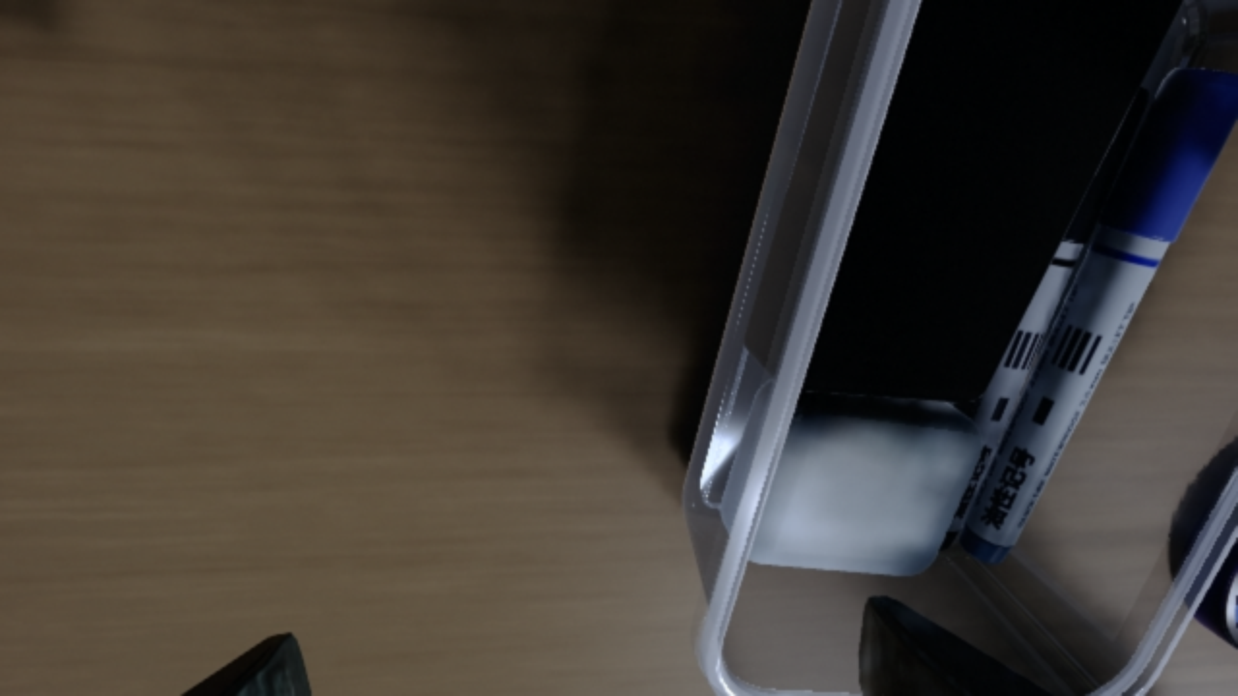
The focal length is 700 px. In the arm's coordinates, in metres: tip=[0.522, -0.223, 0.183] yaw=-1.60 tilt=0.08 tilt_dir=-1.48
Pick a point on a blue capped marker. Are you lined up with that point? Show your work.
Blue capped marker: pixel (1167, 176)
Spot straight below the gripper: (547, 358)
Error right in the picture ≈ 0.155 m
Error up in the picture ≈ 0.048 m
Picture right, in the arm's axes = (cos(yaw), sin(yaw)) = (cos(-1.60), sin(-1.60)) = (-0.029, -1.000)
Picture up, in the arm's axes = (-sin(yaw), cos(yaw)) = (1.000, -0.029)
Move = error right × picture right + error up × picture up = 0.155 × (-0.029, -1.000) + 0.048 × (1.000, -0.029) = (0.044, -0.156) m
Target = tip + move = (0.522, -0.223) + (0.044, -0.156) = (0.566, -0.379) m
Distance to move = √(0.044² + (-0.156)²) = 0.162 m
Lined up (within 0.02 m)? 0.162 ≥ 0.02, so no
